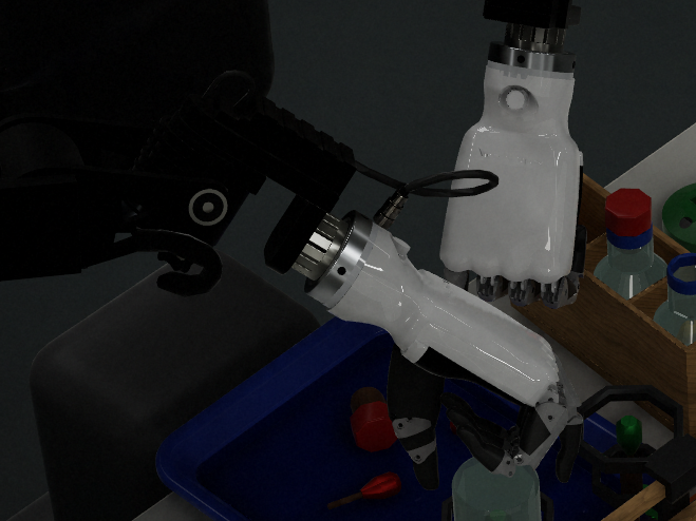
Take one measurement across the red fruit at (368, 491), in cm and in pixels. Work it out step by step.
Real size ~ 5.0 cm
Edge pixels: (327, 507), (400, 480)
Size in the image = sqrt((400 - 327)**2 + (507 - 480)**2) = 78 px
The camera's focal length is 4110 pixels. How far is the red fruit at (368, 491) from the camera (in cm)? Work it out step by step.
Depth = focal length * real size / size in the image = 4110 * 5.0 / 78 = 263.5 cm
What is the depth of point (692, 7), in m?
4.119
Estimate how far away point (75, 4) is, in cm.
247.0
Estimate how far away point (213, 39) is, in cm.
261.8
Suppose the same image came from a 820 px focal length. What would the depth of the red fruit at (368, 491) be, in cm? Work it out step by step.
Depth = focal length * real size / size in the image = 820 * 5.0 / 78 = 52.6 cm
